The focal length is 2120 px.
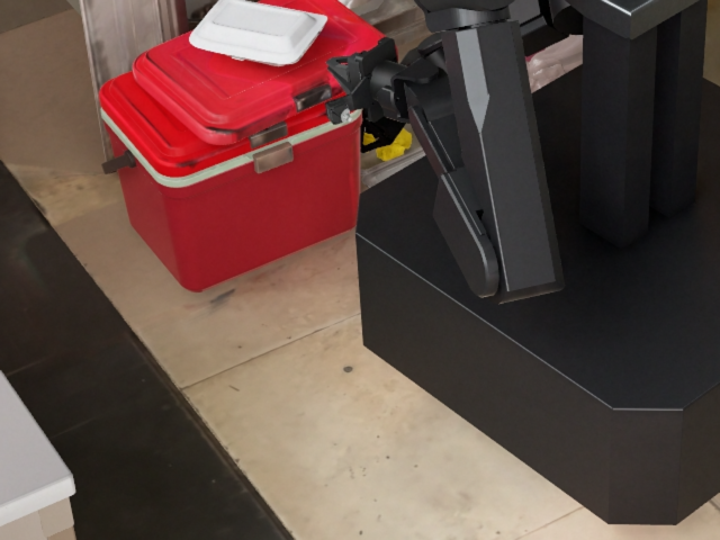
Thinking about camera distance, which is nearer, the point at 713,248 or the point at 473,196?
the point at 473,196

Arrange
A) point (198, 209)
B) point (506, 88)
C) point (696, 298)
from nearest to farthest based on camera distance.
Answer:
point (506, 88) → point (696, 298) → point (198, 209)

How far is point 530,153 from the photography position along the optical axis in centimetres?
257.6

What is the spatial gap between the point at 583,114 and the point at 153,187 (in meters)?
0.681

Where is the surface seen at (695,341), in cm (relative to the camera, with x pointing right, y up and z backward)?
(42.7, -9.1, -270.3)

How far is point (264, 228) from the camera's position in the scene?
3.181 meters

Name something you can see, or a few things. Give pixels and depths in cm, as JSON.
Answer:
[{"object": "red cooler box", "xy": [225, 198], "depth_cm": 310.0}, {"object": "white foam container", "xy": [275, 37], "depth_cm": 303.5}]

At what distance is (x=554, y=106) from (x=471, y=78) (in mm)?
559

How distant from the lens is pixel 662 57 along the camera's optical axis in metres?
2.747

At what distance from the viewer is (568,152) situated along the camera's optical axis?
301.7 cm

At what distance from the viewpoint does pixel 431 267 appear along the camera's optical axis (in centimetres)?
284.1

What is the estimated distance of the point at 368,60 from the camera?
2.841 metres

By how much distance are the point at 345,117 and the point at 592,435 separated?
53.2 centimetres

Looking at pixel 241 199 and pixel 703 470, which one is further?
pixel 241 199

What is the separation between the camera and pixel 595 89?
8.954ft

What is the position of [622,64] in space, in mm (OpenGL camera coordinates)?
(329, 257, -2663)

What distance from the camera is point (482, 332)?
2771mm

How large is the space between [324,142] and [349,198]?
136 millimetres
